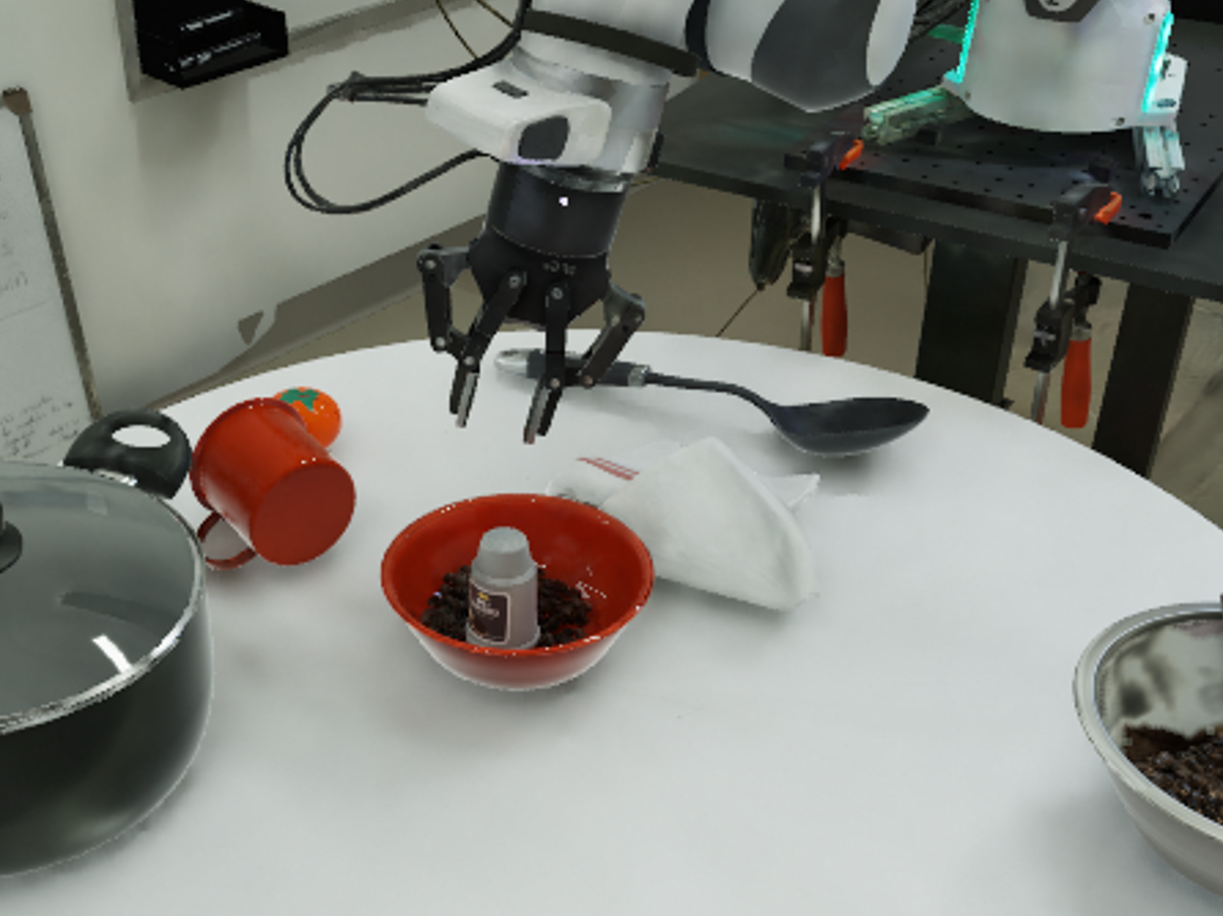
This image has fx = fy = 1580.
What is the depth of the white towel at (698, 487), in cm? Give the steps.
True size: about 10.2 cm
Edges: (671, 580), (714, 436)
Size in pixels = sqrt((714 - 671)^2 + (580 - 436)^2) = 150 px
Distance = focal length * true size / size in pixels = 1580 * 10.2 / 150 = 107.4 cm
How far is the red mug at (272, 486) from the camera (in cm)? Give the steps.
True size: about 11.6 cm
Edges: (266, 397), (278, 564)
Size in pixels = sqrt((278 - 266)^2 + (564 - 397)^2) = 167 px
Distance = focal length * true size / size in pixels = 1580 * 11.6 / 167 = 109.7 cm
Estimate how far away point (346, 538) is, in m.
1.075
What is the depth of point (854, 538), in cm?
105.7
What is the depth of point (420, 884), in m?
0.813
